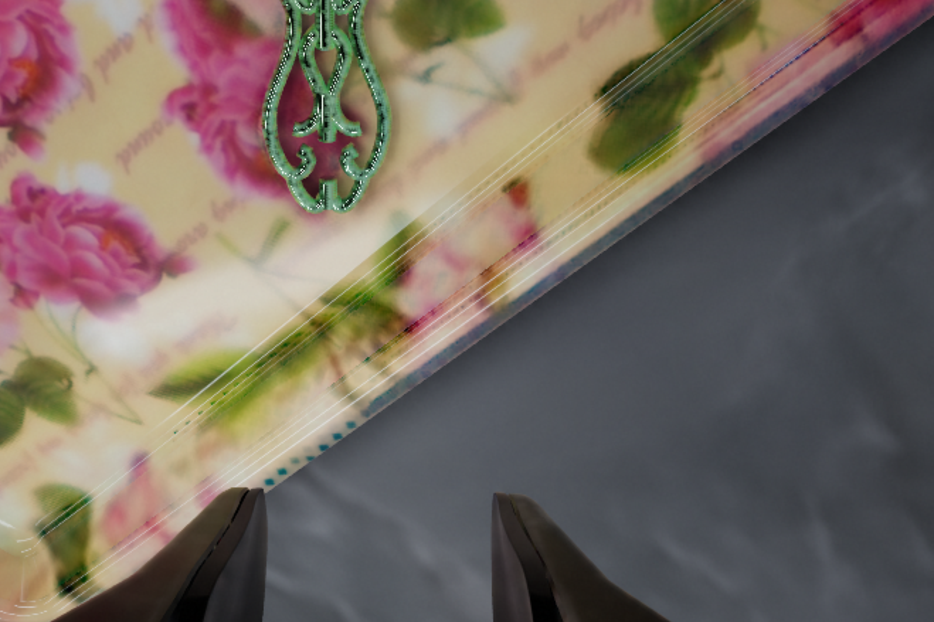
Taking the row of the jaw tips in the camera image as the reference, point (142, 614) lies below it.
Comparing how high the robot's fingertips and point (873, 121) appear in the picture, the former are lower.
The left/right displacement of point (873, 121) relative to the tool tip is 9 cm right.
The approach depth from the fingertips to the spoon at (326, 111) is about 7 cm.
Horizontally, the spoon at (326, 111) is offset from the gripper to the left.
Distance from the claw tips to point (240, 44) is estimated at 9 cm.
